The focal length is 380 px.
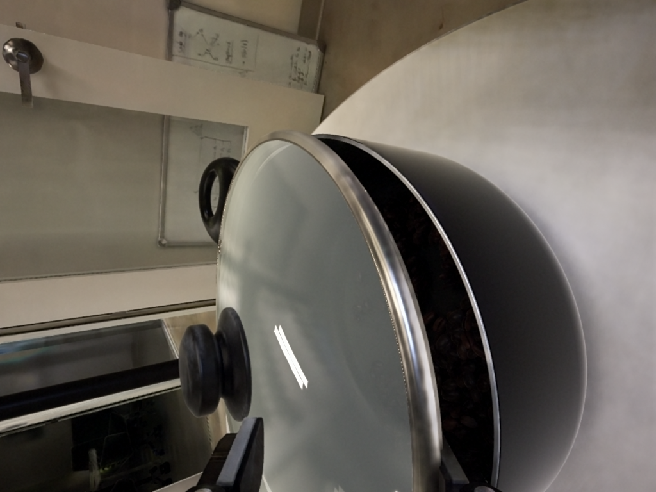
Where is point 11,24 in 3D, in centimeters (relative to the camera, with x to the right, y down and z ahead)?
(-91.2, -63.9, 109.0)

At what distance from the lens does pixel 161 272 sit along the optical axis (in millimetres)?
1482

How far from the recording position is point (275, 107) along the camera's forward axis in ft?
4.846

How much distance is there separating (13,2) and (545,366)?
153.8cm

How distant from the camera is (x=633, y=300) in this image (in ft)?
0.588

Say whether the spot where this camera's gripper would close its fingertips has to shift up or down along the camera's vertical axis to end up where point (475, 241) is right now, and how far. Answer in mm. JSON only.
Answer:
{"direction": "up", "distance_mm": 74}

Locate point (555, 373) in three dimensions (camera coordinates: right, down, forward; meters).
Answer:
(0.090, 0.051, 0.149)

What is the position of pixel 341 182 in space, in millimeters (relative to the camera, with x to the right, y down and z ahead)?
(5, -23, 137)

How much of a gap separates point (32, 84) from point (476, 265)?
1352mm

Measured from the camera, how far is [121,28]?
123.2cm

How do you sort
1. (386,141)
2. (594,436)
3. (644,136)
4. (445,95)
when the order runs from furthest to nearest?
(386,141)
(445,95)
(594,436)
(644,136)

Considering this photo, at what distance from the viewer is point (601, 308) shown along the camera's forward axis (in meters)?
0.190

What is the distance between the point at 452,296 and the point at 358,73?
1.338m

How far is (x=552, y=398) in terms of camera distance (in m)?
0.147

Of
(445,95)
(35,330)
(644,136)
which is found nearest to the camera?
(644,136)

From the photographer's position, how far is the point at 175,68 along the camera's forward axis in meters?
1.236

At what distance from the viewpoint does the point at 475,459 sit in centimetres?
22.8

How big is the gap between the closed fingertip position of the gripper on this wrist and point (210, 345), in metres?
0.075

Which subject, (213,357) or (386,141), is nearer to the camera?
(213,357)

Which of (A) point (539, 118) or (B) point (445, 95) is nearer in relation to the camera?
(A) point (539, 118)

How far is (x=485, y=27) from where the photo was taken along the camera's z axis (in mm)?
232

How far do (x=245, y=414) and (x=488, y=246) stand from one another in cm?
13.6

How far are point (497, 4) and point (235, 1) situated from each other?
3.026 feet

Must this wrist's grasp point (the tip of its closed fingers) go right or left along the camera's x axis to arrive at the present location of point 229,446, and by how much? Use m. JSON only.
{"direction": "left", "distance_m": 0.036}

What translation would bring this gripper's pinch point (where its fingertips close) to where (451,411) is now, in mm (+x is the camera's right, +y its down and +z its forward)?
(74, 33, 96)

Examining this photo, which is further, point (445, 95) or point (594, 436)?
point (445, 95)

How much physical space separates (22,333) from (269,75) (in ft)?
4.290
